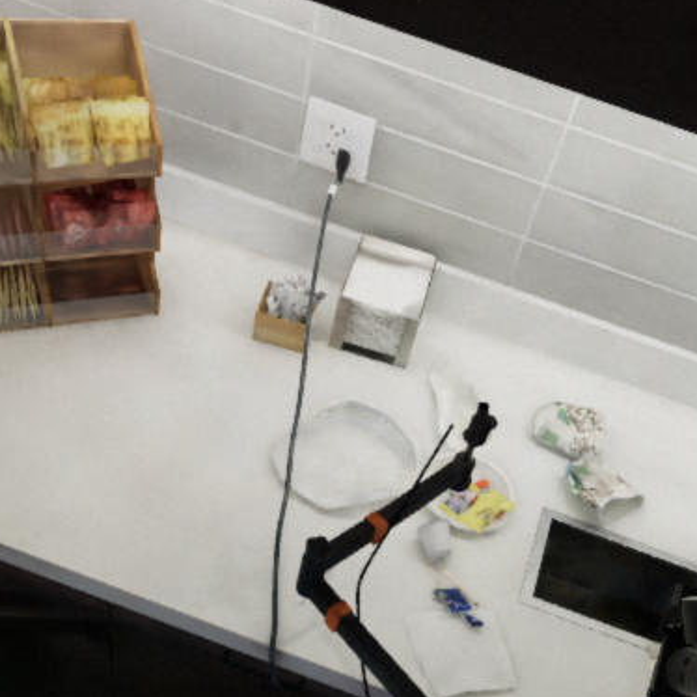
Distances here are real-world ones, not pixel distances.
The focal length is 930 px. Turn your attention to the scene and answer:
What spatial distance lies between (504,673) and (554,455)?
42.3cm

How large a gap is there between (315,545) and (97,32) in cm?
88.1

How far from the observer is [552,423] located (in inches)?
57.73

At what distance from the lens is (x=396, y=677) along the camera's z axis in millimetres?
834

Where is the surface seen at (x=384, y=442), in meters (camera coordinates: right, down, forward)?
(0.057, 0.148, 1.439)

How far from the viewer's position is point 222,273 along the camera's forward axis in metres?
1.675

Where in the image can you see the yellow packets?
(103, 116)

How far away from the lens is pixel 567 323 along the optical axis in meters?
1.613

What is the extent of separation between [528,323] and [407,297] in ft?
0.798

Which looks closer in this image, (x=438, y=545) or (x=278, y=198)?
(x=438, y=545)

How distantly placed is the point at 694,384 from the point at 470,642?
2.230 feet

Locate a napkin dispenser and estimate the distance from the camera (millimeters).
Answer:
(384,280), 1564 millimeters

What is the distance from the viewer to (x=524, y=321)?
164.0 centimetres

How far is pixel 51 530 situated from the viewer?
1229 millimetres

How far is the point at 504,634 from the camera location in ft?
4.018

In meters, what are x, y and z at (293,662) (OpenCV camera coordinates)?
(-0.071, 0.404, 1.162)

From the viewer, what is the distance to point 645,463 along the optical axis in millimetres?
1513

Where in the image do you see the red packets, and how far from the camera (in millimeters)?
(75, 205), 1383 millimeters

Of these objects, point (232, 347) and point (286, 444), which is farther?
point (232, 347)

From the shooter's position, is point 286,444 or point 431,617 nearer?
point 431,617
